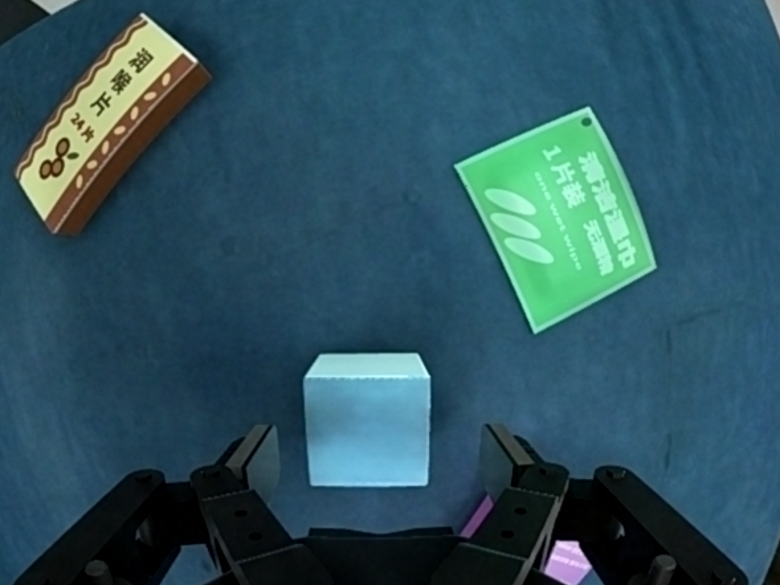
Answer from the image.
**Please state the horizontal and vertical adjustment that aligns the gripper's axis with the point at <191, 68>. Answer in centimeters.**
9.3 cm to the left / 17.0 cm up.

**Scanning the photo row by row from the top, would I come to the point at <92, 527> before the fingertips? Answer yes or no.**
No.

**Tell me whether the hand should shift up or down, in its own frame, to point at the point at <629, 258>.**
Up.

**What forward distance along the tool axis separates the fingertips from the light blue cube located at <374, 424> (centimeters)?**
1.5 cm.

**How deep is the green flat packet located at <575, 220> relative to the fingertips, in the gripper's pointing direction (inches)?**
2.3 in.

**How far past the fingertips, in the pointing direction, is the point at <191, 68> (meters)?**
0.042 m.

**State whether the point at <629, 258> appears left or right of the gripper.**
Right.

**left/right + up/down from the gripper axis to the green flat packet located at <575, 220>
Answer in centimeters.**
10.2 cm to the right / 9.2 cm up.

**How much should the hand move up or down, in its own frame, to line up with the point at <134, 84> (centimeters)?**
16.6 cm up.

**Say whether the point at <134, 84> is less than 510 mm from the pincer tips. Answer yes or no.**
Yes.

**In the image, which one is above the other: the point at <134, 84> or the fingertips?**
The point at <134, 84>.

